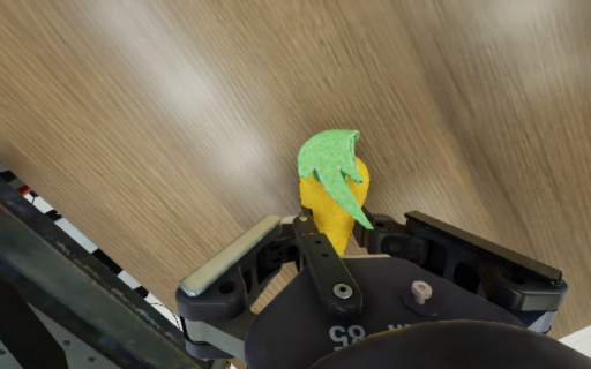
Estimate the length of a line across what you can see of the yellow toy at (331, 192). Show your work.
Physical size ≈ 4.2 cm
Endpoints: (300, 195), (368, 189)
Size in the image = sqrt((368 - 300)^2 + (195 - 189)^2) = 68 px
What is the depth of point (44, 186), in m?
0.17
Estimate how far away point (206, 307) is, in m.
0.07
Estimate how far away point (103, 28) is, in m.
0.14
